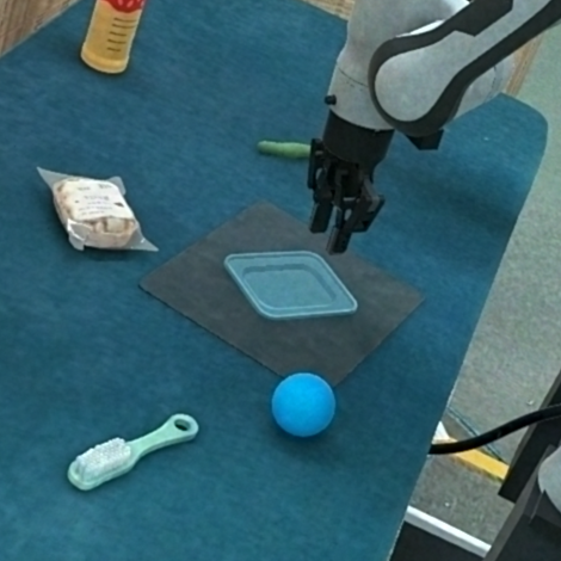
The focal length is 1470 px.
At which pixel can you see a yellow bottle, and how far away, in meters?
(124, 11), 1.949 meters

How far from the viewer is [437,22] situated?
1.492 meters

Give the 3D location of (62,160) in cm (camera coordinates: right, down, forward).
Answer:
(-26.4, -14.5, 178.8)

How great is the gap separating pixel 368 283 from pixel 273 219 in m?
0.148

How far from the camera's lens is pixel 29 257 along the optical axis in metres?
1.607

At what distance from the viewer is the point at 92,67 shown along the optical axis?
78.86 inches

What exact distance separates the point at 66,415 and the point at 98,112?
60.1 cm

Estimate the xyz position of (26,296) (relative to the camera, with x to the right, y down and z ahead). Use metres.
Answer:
(-0.266, 0.017, 1.550)

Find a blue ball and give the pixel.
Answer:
(303, 395)

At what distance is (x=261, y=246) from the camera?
5.822 ft

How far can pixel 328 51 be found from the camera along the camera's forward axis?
2.300 m

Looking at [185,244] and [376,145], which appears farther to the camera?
[185,244]

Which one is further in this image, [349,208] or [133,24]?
[133,24]

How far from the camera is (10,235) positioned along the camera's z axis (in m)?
1.628

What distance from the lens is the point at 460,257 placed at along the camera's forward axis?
1917 mm

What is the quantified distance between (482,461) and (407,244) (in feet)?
3.095

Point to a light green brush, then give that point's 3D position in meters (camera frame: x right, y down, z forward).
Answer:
(85, 470), at (-0.177, 0.173, 1.337)

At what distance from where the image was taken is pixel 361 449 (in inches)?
60.08

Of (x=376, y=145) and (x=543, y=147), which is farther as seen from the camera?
(x=543, y=147)

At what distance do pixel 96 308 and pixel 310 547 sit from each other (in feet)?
1.208
